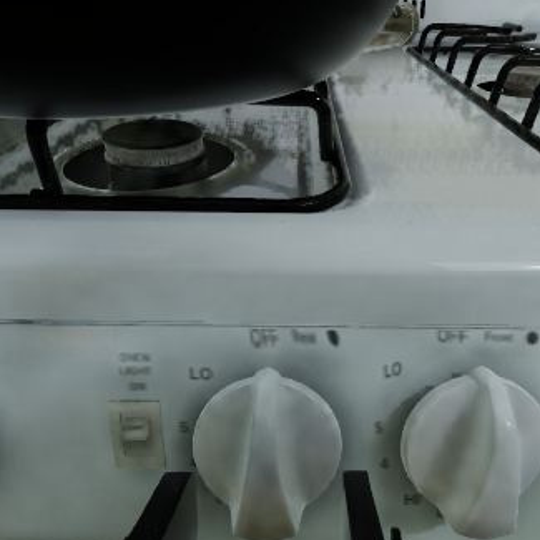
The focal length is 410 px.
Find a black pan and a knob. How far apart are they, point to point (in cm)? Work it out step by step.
Black pan: pixel (60, 34), depth: about 10.2 cm
Knob: pixel (258, 426), depth: about 12.1 cm
Offset in the image plane: about 11.2 cm
Depth offset = 12.1 - 10.2 = 1.9 cm
Straight-line distance = sqrt(offset in the image plane^2 + depth offset^2) = sqrt(11.2^2 + 1.9^2) = 11.4 cm
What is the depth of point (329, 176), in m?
0.205
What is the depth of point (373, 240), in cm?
14.0
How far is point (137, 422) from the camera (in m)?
0.142
